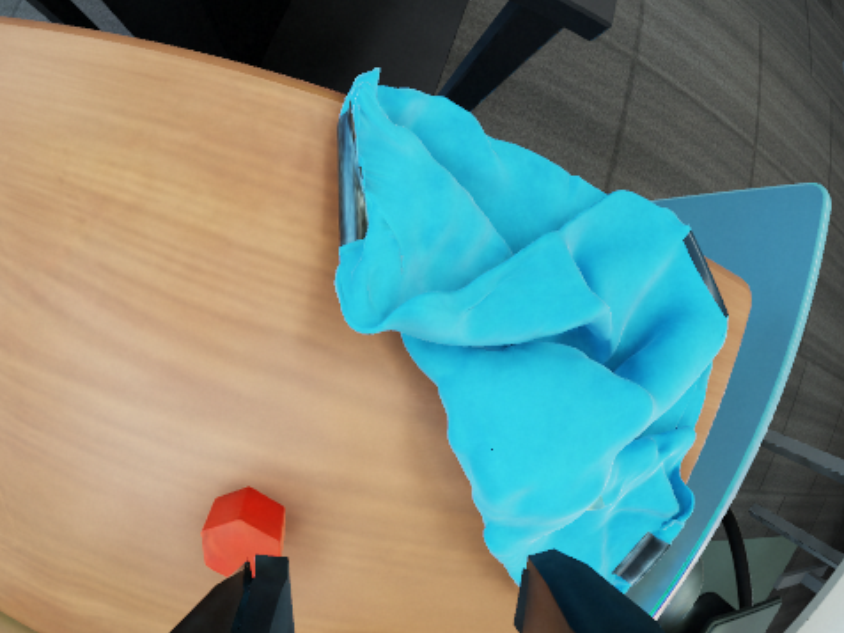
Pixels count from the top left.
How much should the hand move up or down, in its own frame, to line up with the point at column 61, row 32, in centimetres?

In the gripper frame, the vertical correction needed to align with the point at column 61, row 32 is 18.5 centimetres up.

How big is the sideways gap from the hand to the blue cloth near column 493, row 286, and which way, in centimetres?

Laterally, the blue cloth near column 493, row 286 lies away from the gripper tips by 2.9 centimetres right.

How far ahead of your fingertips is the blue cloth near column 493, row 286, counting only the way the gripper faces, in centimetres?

Moving straight along its axis, the tool tip reaches the level of the blue cloth near column 493, row 286 after 5.6 centimetres.

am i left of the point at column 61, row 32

no

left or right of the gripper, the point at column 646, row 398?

To bring the tool in line with the point at column 646, row 398, nudge it right.

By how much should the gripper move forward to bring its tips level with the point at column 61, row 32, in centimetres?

Along where the gripper points, the separation between its tips and the point at column 61, row 32 is 5.5 centimetres.

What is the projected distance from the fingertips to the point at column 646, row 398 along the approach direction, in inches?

Looking down the gripper's axis, the fingertips are behind the point at column 646, row 398 by 1.9 inches.

